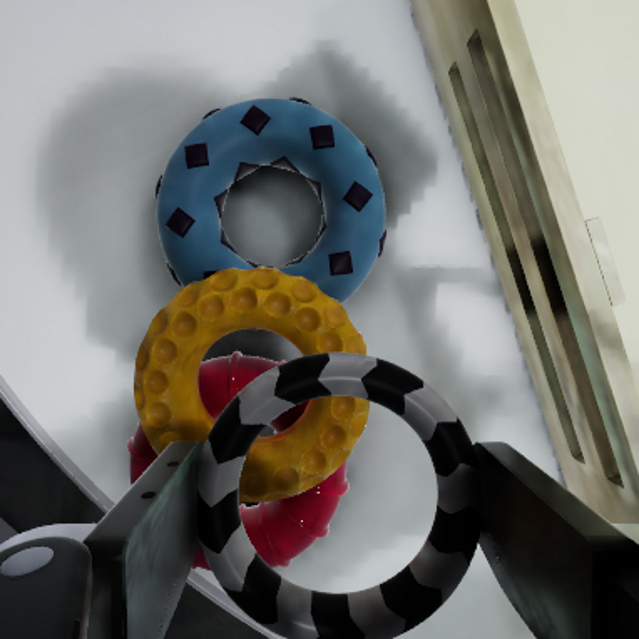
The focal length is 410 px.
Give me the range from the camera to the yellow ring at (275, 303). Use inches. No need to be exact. It's 6in away.
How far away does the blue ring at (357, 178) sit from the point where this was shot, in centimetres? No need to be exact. It's roughly 16cm from the lens.
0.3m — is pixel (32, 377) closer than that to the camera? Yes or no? yes
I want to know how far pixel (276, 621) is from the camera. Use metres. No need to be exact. 0.08m from the camera.
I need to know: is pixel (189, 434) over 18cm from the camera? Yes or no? no
